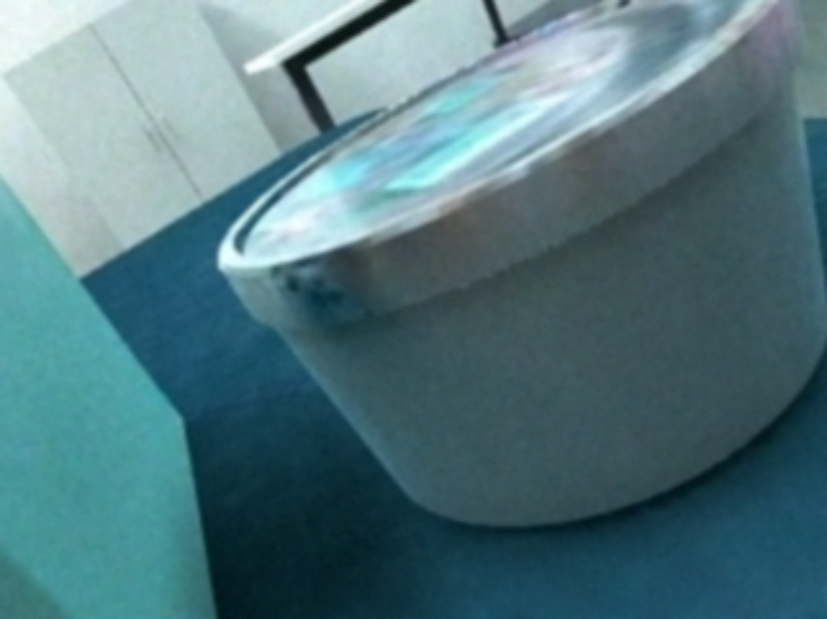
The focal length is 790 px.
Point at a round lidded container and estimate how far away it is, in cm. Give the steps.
Location: (669, 399)
Edges: (377, 457), (819, 244)
Size in the image = sqrt((819 - 377)^2 + (457 - 244)^2) = 491 px
Actual size ≈ 8.2 cm
Depth = focal length * actual size / size in the image = 790 * 8.2 / 491 = 13.2 cm
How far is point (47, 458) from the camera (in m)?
0.131
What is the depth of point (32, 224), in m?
0.231
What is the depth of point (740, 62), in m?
0.102
